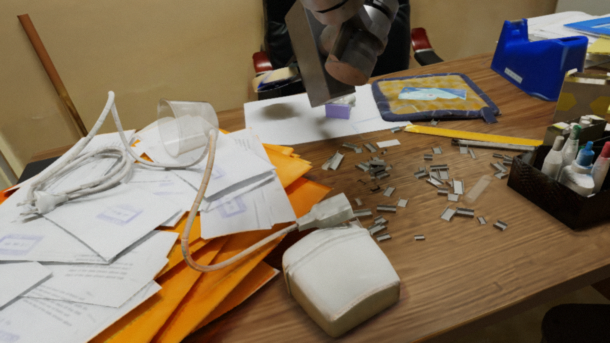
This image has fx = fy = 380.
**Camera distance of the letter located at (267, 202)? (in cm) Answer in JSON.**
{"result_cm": 42.5}

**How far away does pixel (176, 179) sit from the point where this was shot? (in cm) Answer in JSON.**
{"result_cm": 46.3}

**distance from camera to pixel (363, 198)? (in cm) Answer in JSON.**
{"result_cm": 51.1}

